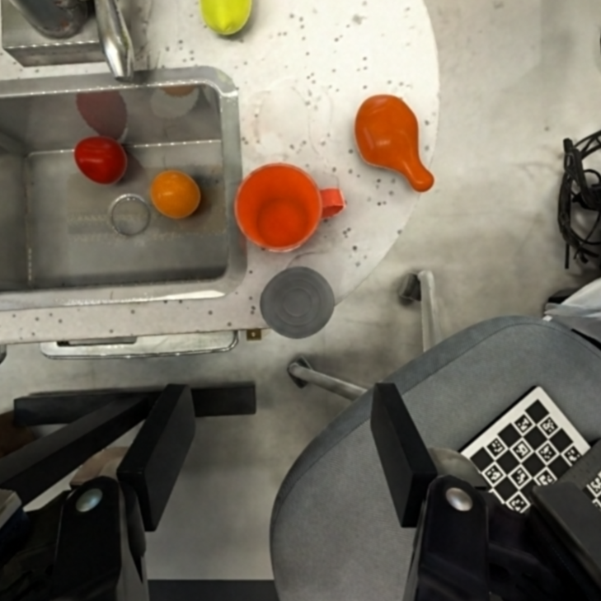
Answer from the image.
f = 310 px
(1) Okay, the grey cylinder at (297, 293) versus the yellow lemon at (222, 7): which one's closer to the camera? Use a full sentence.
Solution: Of the grey cylinder at (297, 293) and the yellow lemon at (222, 7), the camera is closer to the grey cylinder.
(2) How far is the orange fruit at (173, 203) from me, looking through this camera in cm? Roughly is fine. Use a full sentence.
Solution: The camera is separated from the orange fruit at (173, 203) by 28 cm.
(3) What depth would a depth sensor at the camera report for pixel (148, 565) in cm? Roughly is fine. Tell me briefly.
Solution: The photo places pixel (148, 565) at a depth of 78 cm.
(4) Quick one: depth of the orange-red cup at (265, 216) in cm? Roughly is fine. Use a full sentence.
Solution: The estimated depth of the orange-red cup at (265, 216) from the camera is 24 cm.
